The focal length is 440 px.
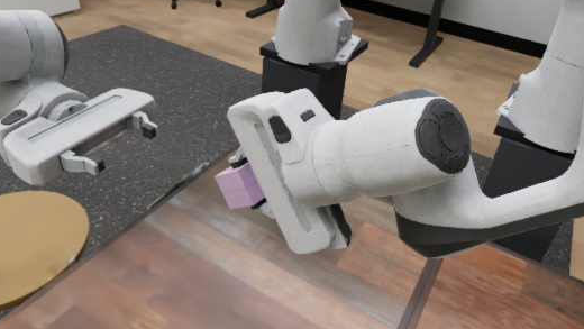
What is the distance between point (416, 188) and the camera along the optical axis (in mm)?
400

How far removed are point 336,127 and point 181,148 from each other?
1681 millimetres

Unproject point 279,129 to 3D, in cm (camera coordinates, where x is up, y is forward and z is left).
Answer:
(3.9, 46.4, 1.2)

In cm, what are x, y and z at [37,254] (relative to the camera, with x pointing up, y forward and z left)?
(-18.0, 98.1, 52.5)

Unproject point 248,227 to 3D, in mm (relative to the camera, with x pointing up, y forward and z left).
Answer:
(-98, 743, 67)

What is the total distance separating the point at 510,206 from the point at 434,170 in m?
0.10

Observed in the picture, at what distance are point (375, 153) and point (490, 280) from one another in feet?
1.37

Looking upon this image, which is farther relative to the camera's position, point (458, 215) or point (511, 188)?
point (511, 188)

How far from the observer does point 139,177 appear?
1.86 m

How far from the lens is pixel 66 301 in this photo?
62.2 centimetres

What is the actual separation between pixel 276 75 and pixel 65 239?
582 mm

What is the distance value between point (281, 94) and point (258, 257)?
292mm

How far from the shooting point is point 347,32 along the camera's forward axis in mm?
953

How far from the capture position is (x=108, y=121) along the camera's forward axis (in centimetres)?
61.8

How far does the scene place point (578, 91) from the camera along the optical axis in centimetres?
64.8

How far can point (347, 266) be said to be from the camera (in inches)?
27.21

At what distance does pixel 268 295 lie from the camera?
64.4 centimetres

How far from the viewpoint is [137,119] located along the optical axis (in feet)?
2.12

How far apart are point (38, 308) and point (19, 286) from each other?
0.37m
